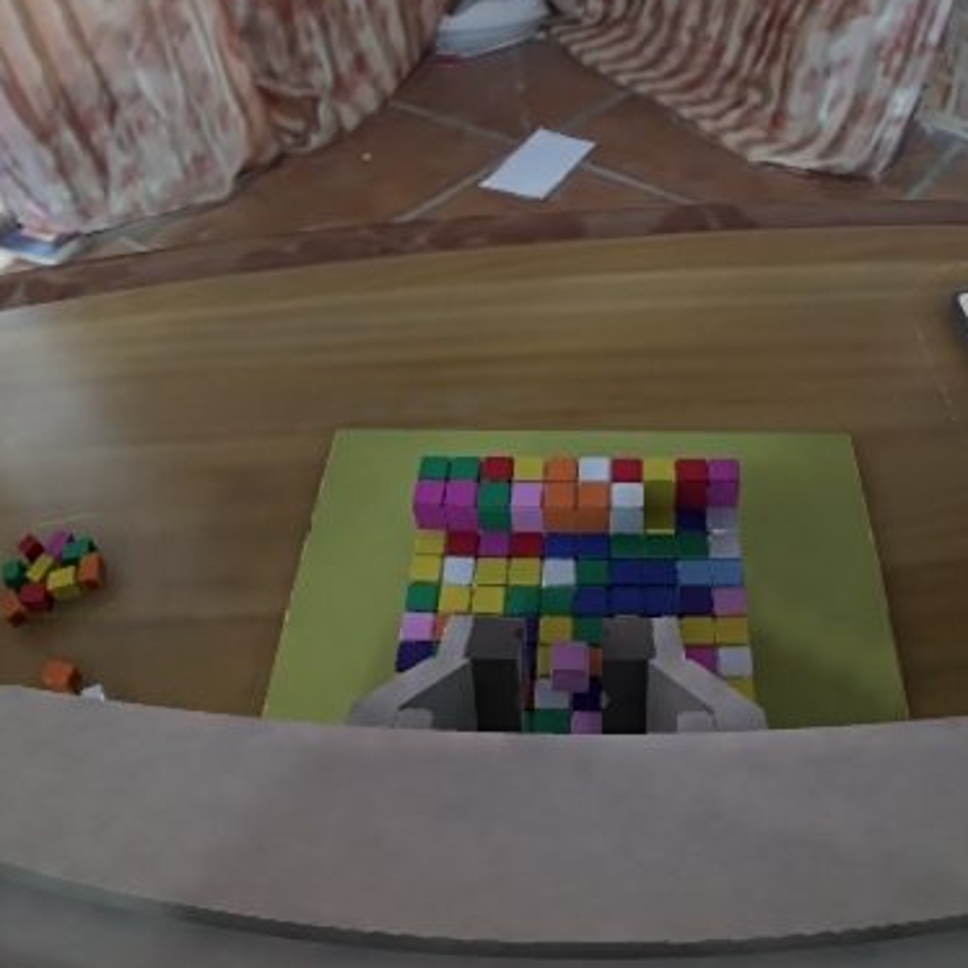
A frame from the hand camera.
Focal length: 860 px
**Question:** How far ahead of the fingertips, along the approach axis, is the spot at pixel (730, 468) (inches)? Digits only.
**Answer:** 2.1

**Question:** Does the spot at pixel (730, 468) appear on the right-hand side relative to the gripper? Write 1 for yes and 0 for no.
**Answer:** 1

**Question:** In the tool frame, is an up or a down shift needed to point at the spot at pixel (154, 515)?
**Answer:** down

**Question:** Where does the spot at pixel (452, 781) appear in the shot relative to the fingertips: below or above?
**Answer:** below

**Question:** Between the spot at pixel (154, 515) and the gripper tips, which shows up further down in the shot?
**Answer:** the gripper tips

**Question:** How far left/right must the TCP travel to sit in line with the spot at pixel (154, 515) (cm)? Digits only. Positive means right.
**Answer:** -15.9

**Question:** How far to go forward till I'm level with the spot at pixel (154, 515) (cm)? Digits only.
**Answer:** 12.0

